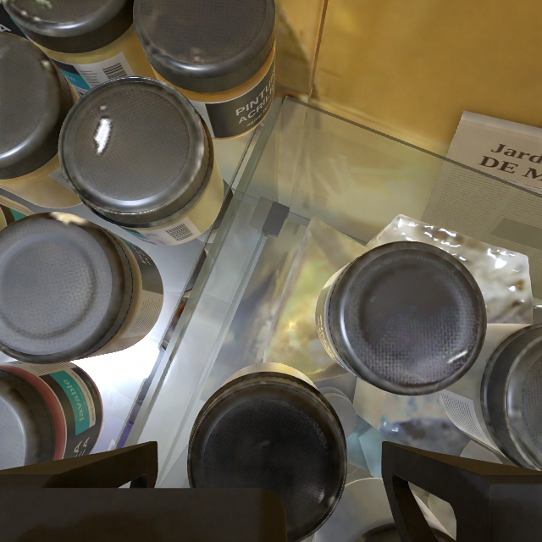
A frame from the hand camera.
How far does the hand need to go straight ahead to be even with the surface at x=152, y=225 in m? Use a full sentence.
Along the tool axis, the surface at x=152, y=225 sits beyond the tool tip by 0.038 m.

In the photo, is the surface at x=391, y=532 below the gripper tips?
Yes.

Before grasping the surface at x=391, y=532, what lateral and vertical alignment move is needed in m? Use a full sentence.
To point right at the surface at x=391, y=532, I need to shift 0.053 m right and 0.040 m down.

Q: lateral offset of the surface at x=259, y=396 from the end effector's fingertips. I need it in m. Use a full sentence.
Centering the tool tip on the surface at x=259, y=396 calls for a sideways translation of 0.004 m left.

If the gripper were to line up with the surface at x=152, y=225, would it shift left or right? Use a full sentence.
From the hand's current position, the surface at x=152, y=225 is to the left.

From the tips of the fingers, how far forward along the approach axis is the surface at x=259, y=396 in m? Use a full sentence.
The surface at x=259, y=396 lies ahead of the gripper tips, along the gripper axis, by 0.010 m.

